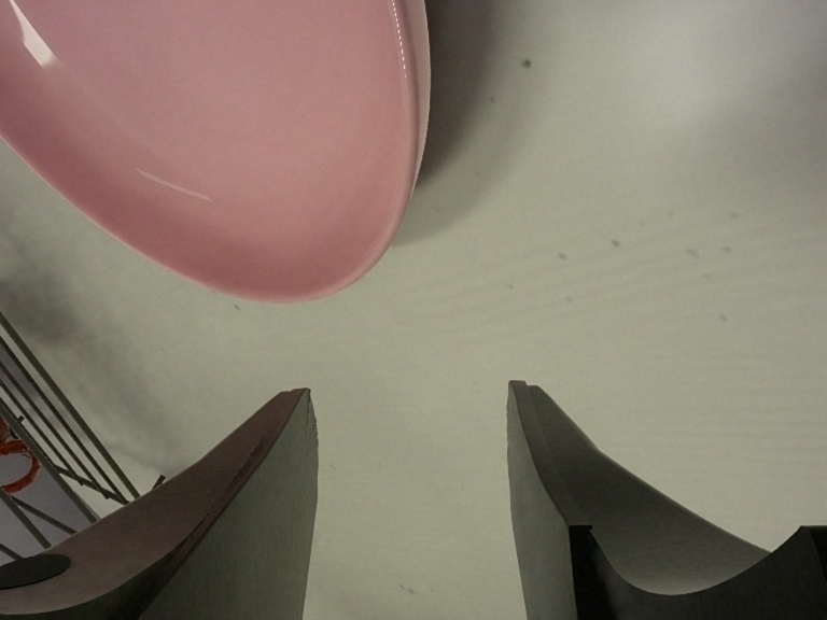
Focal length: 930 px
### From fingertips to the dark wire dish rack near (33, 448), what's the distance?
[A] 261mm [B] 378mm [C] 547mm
[B] 378mm

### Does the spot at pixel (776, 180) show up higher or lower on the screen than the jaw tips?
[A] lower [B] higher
[B] higher

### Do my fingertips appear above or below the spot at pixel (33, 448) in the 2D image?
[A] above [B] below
[A] above

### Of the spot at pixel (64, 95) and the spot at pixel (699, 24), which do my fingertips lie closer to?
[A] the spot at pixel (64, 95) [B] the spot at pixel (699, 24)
[B] the spot at pixel (699, 24)

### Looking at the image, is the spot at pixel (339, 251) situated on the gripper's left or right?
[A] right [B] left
[B] left

